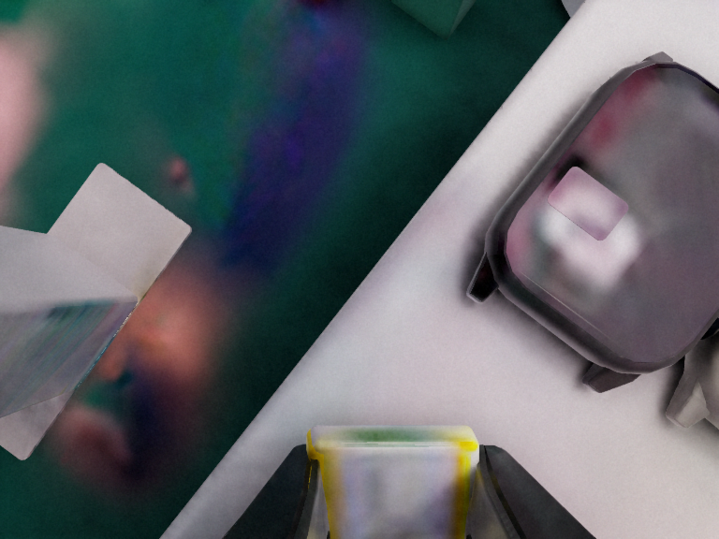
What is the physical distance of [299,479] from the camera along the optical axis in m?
0.092

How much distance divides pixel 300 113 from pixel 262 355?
90 millimetres

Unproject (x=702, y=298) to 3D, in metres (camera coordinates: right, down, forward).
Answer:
(0.052, 0.004, 0.113)

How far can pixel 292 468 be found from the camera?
97 mm

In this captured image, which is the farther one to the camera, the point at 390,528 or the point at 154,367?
the point at 154,367

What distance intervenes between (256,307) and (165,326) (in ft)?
0.111

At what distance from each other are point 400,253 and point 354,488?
0.043 metres

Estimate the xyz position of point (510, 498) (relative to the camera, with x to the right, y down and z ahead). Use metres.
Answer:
(0.018, 0.027, 0.088)

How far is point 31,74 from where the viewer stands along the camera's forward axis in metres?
0.277

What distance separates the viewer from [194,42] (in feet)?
0.913

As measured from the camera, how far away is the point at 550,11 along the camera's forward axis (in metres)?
0.281

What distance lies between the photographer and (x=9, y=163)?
27.6cm

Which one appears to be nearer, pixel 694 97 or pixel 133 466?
pixel 694 97

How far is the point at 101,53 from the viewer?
27.8 centimetres

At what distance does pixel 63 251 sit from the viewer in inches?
10.12

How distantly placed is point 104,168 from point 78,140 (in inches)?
0.61

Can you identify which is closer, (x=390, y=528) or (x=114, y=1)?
(x=390, y=528)
